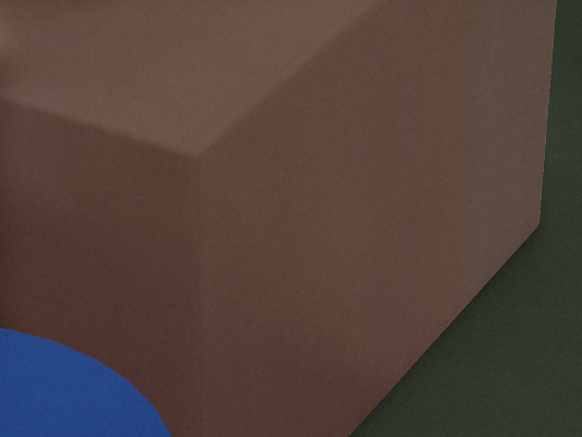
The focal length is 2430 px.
Estimate depth: the spot at pixel x=376, y=130. Reply in plain English.
1.92m or so.
The spot at pixel x=334, y=310 and the spot at pixel x=394, y=163: distance? Reply in plain English.
0.13m or so.
The spot at pixel x=394, y=163 is how far from the camera? Reply in plain English.
I'd say 1.97m.
